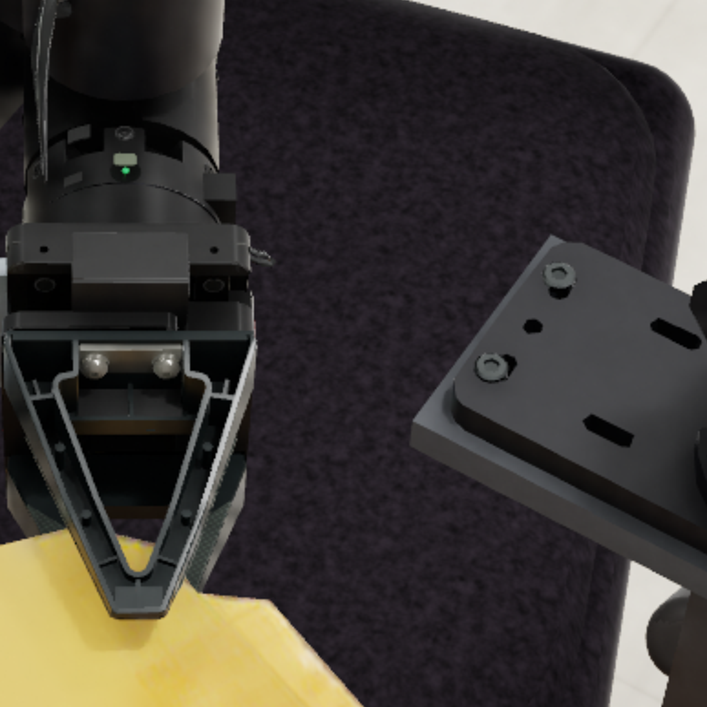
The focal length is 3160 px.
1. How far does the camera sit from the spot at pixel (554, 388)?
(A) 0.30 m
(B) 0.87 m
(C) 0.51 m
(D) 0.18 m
B
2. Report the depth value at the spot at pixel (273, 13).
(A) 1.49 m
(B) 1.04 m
A
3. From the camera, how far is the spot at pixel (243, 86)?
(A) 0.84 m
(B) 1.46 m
B
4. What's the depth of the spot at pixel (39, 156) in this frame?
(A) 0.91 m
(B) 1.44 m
A
